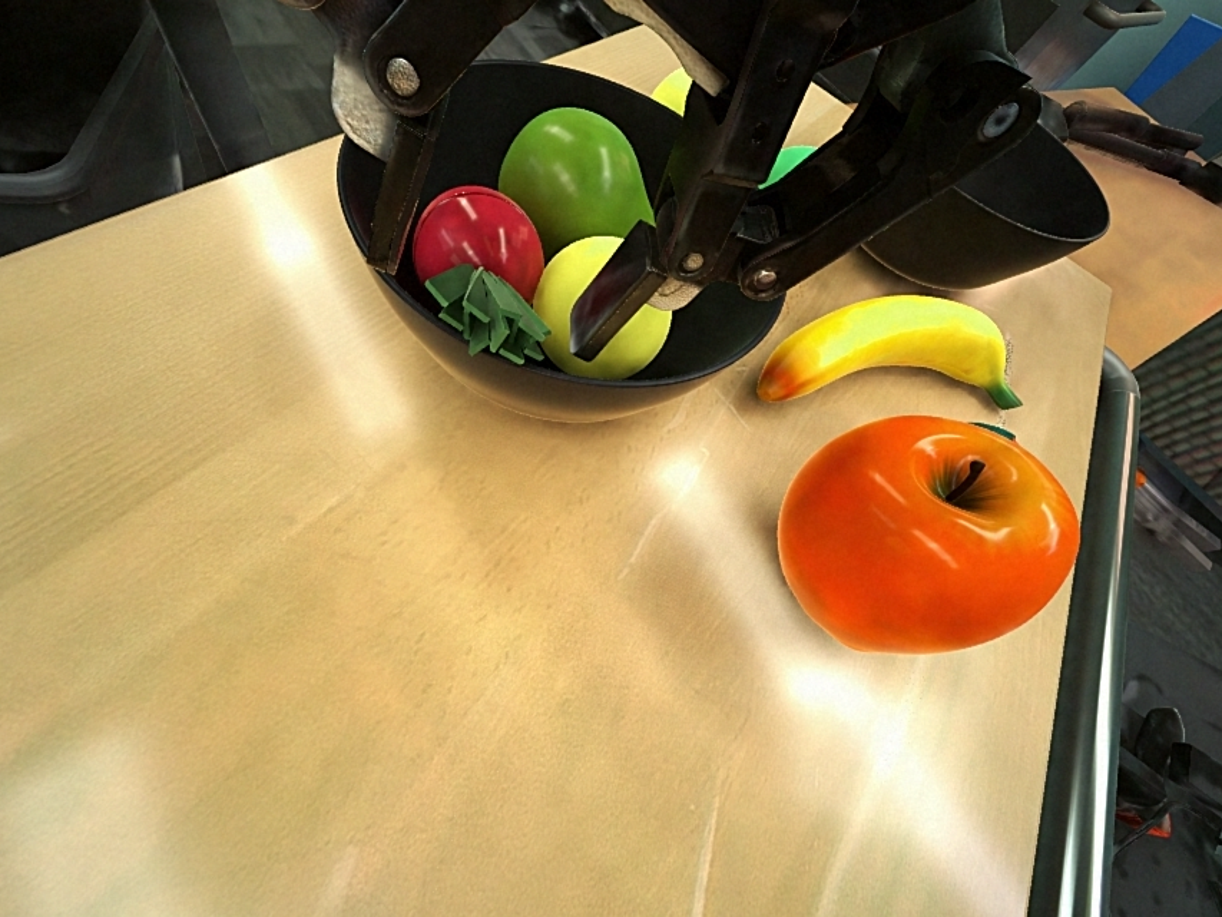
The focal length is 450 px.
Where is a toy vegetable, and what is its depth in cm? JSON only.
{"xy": [460, 270], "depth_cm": 14.3}
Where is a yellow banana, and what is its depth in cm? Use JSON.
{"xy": [874, 331], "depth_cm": 22.7}
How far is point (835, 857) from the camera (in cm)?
15.6
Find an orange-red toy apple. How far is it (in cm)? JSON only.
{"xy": [950, 515], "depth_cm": 12.1}
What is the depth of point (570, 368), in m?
0.186
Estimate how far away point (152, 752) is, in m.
0.127
